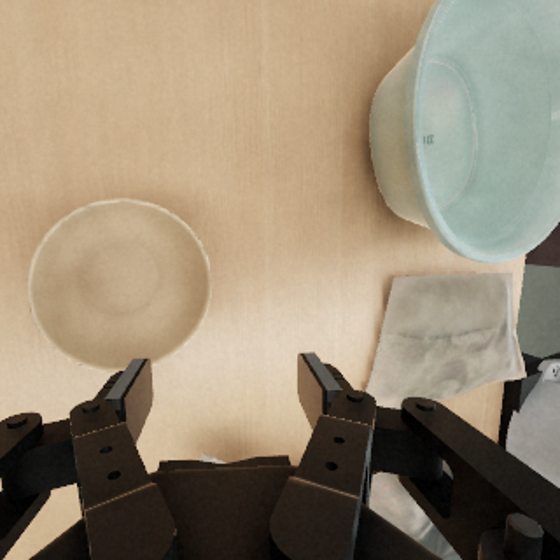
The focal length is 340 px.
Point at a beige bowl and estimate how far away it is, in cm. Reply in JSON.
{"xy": [116, 273], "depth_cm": 23.2}
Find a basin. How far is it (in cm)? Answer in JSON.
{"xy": [468, 175], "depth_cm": 36.1}
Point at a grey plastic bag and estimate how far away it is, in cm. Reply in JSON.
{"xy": [445, 359], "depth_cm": 35.7}
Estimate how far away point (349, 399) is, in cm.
10.2
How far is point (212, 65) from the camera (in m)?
0.24
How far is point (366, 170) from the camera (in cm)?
31.1
